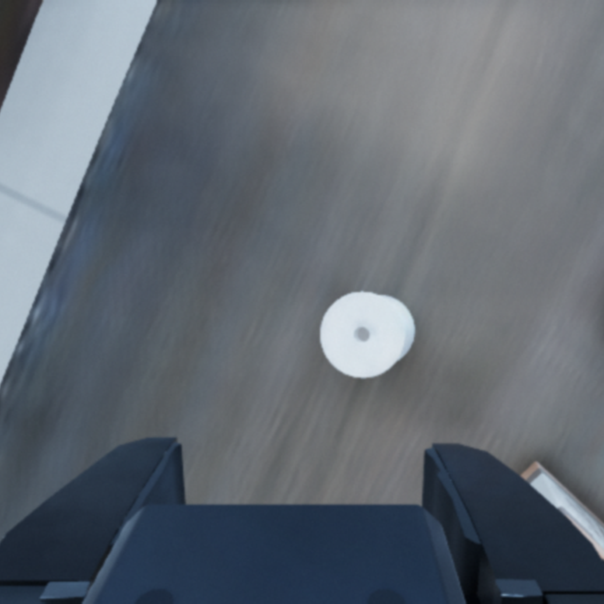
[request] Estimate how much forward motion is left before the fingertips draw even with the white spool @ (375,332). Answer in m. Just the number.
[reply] 0.076
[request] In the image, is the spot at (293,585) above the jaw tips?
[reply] no
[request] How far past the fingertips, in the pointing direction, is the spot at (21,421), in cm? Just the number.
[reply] 14.7
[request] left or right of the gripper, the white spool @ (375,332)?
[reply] right
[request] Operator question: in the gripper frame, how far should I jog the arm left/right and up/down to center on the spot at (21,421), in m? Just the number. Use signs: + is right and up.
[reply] (-0.145, -0.058)
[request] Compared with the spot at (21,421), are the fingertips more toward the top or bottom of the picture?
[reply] bottom
